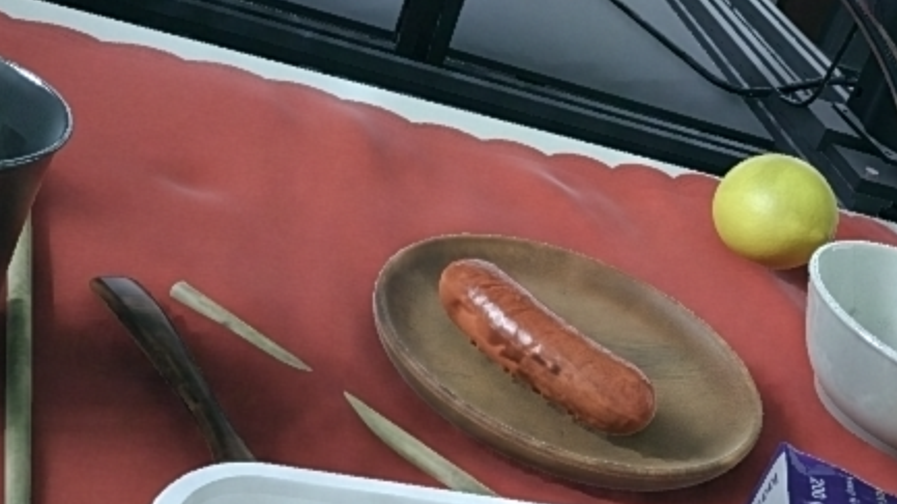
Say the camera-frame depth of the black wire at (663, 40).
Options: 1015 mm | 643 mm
1015 mm

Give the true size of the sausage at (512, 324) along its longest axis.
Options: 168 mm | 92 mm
92 mm

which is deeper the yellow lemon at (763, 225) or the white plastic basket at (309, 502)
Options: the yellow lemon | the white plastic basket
the yellow lemon

